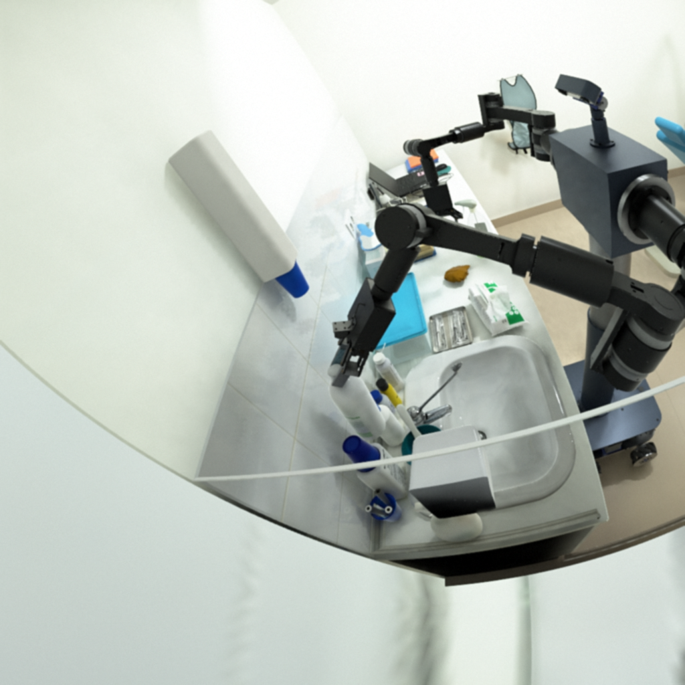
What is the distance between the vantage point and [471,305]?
4.018 feet

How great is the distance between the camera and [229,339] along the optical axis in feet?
1.939

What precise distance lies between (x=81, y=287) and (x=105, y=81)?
0.427 metres

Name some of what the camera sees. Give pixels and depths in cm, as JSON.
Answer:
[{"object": "metal instrument tray", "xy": [446, 314], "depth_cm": 125.0}, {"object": "white round bottle", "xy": [373, 424], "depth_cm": 79.6}]

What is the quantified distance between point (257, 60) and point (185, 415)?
1.436 metres

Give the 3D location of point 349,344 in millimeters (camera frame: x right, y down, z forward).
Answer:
(13, 3, 626)

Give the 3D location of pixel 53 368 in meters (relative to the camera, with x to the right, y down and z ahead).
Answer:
(-0.323, 0.029, 0.291)

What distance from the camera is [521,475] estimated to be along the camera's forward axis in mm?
823

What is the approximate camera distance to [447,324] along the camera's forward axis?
122.5cm

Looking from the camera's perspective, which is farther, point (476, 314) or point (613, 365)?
point (476, 314)

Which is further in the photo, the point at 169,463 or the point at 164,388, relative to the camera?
the point at 164,388

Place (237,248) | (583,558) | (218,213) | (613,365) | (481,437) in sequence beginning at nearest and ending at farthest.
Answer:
1. (613,365)
2. (218,213)
3. (237,248)
4. (481,437)
5. (583,558)

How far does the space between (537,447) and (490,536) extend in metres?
0.302

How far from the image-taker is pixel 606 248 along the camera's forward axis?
642mm

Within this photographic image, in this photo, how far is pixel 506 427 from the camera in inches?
38.39

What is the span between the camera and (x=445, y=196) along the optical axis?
110.5 centimetres

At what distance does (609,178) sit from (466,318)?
731 millimetres

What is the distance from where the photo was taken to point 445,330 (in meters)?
1.207
